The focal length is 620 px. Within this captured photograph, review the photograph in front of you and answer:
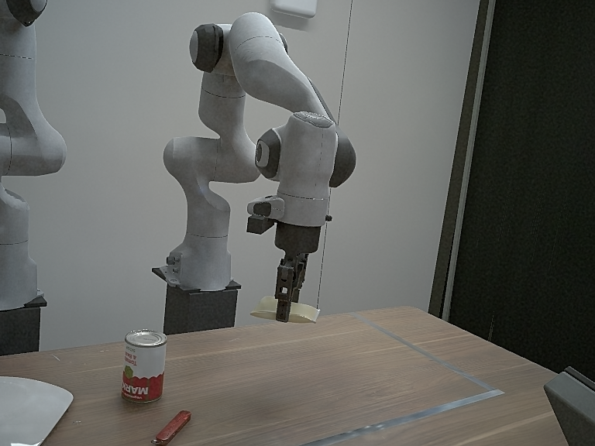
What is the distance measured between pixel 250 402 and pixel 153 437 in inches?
7.60

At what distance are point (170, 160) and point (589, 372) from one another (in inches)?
74.19

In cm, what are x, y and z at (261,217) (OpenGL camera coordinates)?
(-6.0, 0.8, -102.5)

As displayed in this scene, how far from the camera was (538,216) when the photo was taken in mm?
2624

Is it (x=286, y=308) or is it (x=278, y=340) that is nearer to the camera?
(x=286, y=308)

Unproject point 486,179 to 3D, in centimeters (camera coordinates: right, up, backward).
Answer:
(86.1, 20.0, -282.7)

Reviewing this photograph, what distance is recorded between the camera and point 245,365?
118.8 centimetres

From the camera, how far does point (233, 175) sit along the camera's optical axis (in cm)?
157.4

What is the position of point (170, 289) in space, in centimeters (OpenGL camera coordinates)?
(-34.0, -18.0, -166.3)

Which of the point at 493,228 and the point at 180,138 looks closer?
the point at 180,138

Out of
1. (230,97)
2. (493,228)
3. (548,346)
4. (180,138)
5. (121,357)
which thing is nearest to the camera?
(121,357)

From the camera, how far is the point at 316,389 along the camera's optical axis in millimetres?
1124

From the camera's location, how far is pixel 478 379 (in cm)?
125.5

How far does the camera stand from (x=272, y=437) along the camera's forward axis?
94.8 centimetres

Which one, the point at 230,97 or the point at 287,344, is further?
the point at 230,97

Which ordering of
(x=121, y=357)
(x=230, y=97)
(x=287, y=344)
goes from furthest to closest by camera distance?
(x=230, y=97), (x=287, y=344), (x=121, y=357)

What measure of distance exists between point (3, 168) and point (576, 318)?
2.172 meters

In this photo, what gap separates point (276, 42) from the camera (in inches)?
47.56

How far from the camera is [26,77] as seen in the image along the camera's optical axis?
1253 mm

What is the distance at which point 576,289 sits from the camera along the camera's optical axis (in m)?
2.482

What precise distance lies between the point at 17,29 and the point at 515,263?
2.185 m

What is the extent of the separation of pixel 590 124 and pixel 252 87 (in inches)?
68.79

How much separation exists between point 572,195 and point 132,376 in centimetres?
206.8
